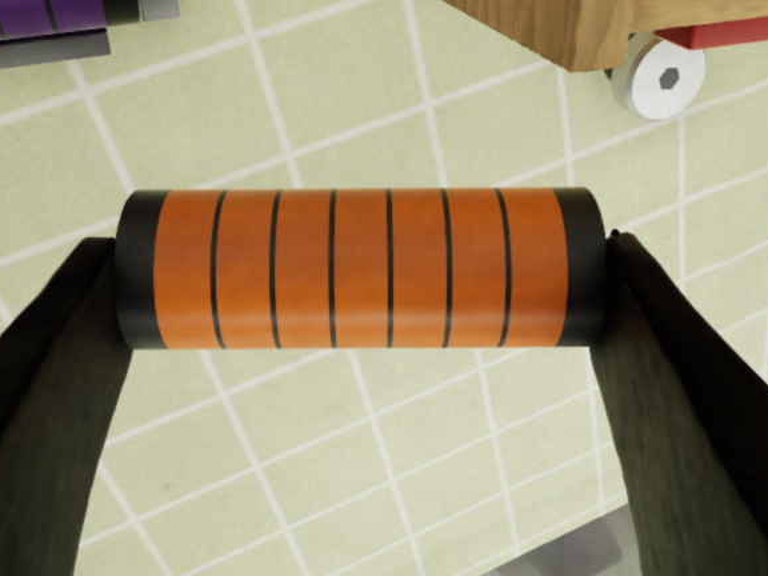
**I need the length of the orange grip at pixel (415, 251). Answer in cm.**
8.3 centimeters.

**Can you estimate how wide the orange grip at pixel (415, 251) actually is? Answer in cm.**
2.9 centimeters.

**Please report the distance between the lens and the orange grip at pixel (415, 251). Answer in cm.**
13.2 centimeters.

